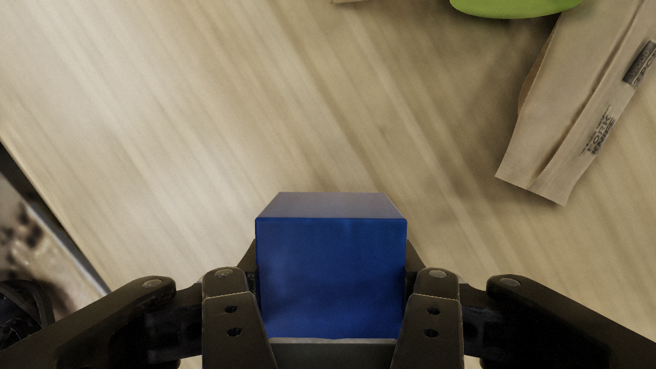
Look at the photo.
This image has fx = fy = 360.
> What is the distance between the camera and pixel (432, 106), in inches?
7.3
> How far from the camera would you say pixel (357, 70) is, in inches?
7.2
> What is the Euclidean distance between pixel (569, 204) and pixel (241, 232), in inches?
7.0
> Are the camera and pixel (106, 325) separated by more than 6.9 inches?
nope
> Using depth, how far is pixel (332, 109) from pixel (106, 325), in inches?
5.4
> Judging from the image, how far is pixel (432, 106) from pixel (357, 70), in inches?
1.7
> i need the depth for pixel (241, 232)
Use inches.
7.9
